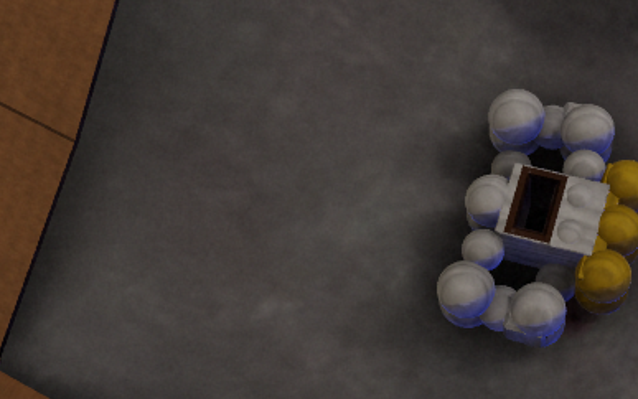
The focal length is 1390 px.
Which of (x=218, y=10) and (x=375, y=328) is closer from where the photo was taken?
(x=375, y=328)

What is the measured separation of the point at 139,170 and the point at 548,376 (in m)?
0.130

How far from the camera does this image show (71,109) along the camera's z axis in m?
0.371

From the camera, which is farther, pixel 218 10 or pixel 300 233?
pixel 218 10

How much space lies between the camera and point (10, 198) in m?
0.381

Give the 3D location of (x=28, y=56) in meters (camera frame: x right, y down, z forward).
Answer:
(-0.079, -0.039, 0.374)

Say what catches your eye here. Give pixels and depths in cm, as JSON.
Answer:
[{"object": "yellow white block", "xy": [592, 246], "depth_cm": 35.5}]

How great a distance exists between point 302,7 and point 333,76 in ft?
0.083

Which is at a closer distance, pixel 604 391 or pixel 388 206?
pixel 604 391

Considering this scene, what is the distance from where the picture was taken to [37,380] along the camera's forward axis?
38.7cm

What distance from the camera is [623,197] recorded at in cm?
35.9

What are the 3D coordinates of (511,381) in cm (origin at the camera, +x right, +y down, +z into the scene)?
(5.1, 4.8, 37.0)

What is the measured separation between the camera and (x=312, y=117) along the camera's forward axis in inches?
15.88

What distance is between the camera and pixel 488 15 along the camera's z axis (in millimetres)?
407

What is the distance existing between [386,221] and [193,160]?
0.060 m

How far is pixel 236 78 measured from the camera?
16.18 inches

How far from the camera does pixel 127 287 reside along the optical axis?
0.393 meters
